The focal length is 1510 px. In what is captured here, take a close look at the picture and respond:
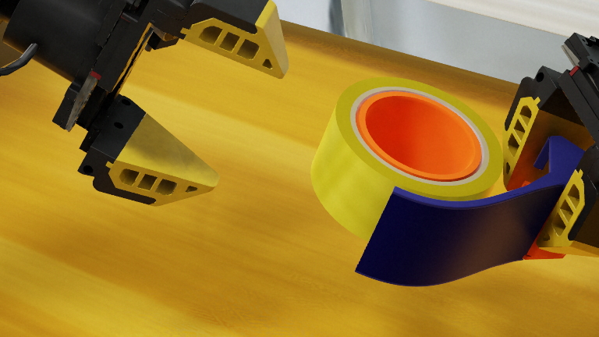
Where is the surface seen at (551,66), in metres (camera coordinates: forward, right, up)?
(1.867, 0.313, 0.126)

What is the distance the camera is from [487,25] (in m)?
1.898

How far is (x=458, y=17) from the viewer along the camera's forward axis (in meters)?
1.922

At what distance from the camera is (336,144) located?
819mm

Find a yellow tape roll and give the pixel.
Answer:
(357, 205)

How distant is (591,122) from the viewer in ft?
2.634

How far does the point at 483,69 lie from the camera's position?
1942 millimetres

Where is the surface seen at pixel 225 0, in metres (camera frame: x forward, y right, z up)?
(0.803, -0.040, 0.090)

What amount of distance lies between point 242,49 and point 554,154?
0.184 meters

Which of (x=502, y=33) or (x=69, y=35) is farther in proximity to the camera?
(x=502, y=33)

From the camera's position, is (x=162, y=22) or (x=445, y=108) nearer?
(x=162, y=22)

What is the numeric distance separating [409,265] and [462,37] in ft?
3.817

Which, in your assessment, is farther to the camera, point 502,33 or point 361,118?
point 502,33

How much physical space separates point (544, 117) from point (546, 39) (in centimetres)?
102.2

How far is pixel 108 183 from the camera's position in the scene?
859mm

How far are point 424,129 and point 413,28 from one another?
112.5 centimetres

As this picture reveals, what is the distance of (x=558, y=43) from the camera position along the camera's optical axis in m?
1.841

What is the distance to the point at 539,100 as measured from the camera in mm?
845
